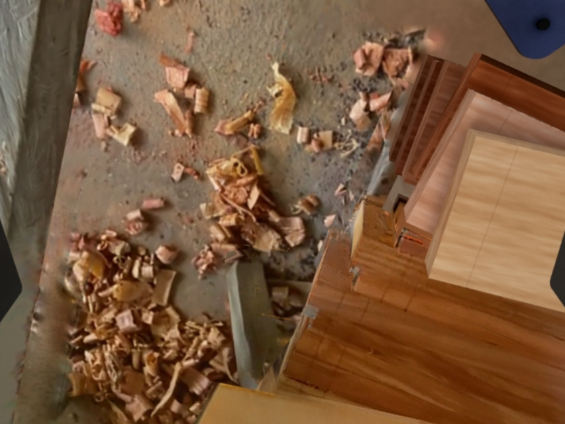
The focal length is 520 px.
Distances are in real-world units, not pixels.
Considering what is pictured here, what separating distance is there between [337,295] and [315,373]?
0.220ft

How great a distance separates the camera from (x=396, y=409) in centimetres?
36.8

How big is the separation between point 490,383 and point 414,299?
0.264ft

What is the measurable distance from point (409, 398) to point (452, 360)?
1.75 inches

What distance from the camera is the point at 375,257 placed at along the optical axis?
32.9cm

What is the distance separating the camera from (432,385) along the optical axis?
356 mm

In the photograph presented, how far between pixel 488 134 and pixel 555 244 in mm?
61

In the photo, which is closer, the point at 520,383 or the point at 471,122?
the point at 471,122

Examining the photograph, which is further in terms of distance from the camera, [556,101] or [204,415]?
[204,415]

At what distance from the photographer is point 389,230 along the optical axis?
0.355m

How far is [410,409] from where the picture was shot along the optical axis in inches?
14.40

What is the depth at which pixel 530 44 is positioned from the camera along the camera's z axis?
0.724 meters

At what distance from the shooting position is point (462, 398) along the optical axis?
0.354m

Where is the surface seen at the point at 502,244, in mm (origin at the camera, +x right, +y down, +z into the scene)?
(106, 16, 247)

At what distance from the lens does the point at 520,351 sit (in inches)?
13.10

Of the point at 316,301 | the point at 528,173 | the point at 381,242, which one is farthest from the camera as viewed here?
the point at 316,301

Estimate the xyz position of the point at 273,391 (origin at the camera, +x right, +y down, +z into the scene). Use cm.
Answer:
(-0.6, 13.4, 38.6)

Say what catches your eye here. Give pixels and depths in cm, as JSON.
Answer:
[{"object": "orange-brown wooden block", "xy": [518, 401], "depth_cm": 34.5}]
